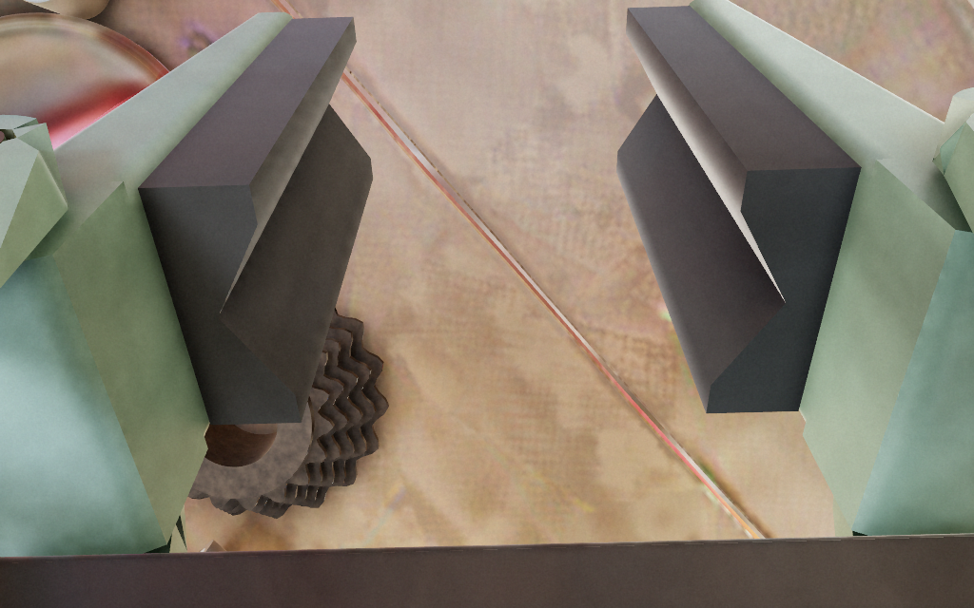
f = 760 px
[request] hey which is nearer the gripper tips, the spot at pixel (440, 152) or the spot at pixel (667, 504)?
[reply] spot at pixel (440, 152)
[request] Are my finger tips less than 0.22 meters off from the spot at pixel (478, 106)? (yes/no)
[reply] yes
